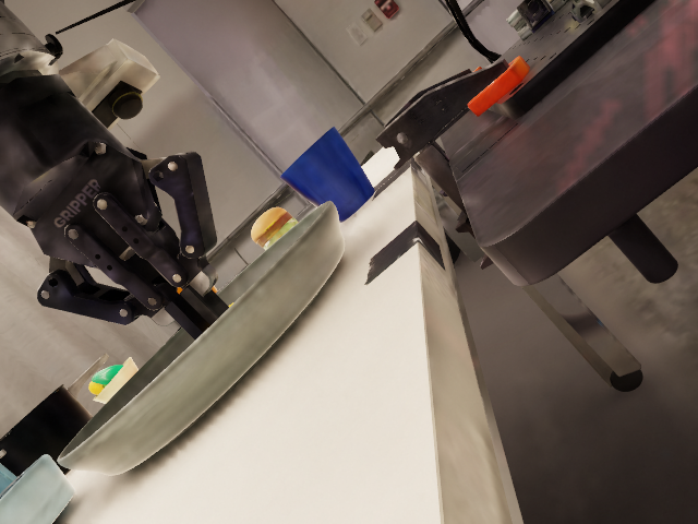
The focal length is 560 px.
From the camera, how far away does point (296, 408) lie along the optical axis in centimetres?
20.8

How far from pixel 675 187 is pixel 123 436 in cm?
191.0

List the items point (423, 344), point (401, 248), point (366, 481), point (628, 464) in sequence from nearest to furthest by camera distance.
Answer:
point (366, 481), point (423, 344), point (401, 248), point (628, 464)

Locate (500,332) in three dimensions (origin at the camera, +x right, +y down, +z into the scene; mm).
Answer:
(505, 235, 1887)

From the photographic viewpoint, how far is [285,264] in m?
0.31

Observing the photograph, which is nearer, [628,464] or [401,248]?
[401,248]

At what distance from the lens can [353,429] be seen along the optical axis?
6.09 inches

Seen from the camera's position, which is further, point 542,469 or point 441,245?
point 542,469

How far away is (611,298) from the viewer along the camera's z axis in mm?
1557

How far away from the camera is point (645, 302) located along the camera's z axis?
4.688 feet

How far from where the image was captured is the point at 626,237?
0.36 m

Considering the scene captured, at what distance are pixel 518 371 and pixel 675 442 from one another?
59.1 cm

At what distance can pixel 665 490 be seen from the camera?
0.97 m

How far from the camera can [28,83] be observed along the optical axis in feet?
0.97

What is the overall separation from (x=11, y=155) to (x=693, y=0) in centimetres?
32.7

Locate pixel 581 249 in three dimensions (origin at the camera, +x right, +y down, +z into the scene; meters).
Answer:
(0.074, -0.004, 0.179)

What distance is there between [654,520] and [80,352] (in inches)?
66.75
